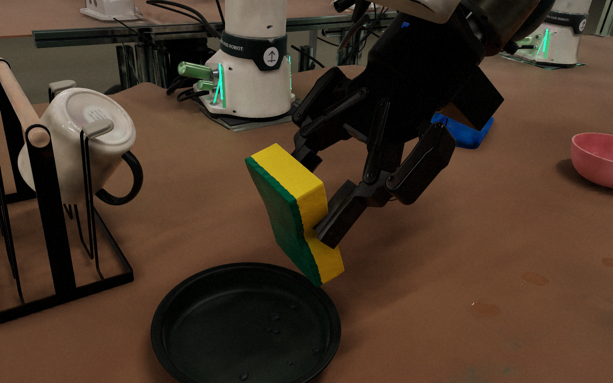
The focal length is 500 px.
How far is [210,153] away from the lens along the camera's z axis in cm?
80.5

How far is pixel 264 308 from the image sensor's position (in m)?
0.495

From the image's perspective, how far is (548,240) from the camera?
25.56 inches

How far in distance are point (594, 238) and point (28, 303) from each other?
2.189 ft

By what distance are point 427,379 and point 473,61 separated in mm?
269

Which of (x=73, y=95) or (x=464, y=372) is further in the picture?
(x=73, y=95)

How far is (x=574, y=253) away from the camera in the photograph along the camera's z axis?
625mm

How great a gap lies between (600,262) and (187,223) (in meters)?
0.510

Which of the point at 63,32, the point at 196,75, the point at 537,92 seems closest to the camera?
the point at 196,75

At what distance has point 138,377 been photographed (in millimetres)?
417

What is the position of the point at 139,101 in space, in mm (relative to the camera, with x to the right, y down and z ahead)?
(-330, -178, 990)

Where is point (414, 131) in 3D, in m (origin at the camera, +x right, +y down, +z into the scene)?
(0.081, -0.045, 0.378)

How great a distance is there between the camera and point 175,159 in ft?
2.547

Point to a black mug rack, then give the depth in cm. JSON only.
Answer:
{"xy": [41, 160], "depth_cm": 41.8}

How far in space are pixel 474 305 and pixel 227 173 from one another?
39.7 centimetres

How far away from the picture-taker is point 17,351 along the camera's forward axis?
1.417 ft

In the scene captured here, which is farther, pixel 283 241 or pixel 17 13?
pixel 17 13

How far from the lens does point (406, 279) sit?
0.557 metres
